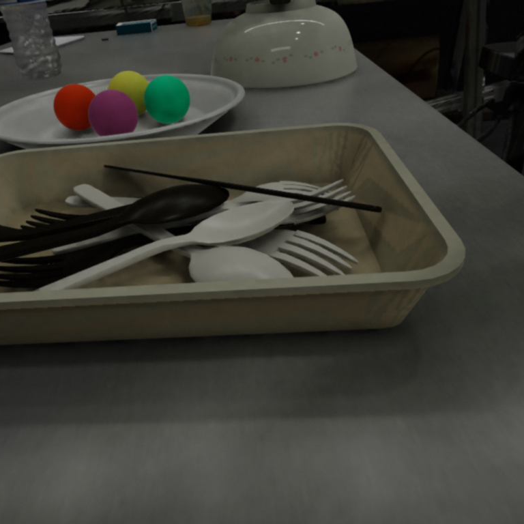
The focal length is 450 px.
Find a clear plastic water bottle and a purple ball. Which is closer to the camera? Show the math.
Clear plastic water bottle: at (30, 46), depth ≈ 62.1 cm
Purple ball: at (108, 104), depth ≈ 34.4 cm
Depths: 34.4 < 62.1
Answer: purple ball
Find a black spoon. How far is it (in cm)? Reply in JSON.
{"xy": [192, 196], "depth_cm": 21.4}
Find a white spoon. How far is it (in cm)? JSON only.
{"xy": [252, 214], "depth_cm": 21.1}
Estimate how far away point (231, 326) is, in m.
0.161
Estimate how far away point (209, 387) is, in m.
0.151
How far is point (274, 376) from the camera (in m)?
0.152
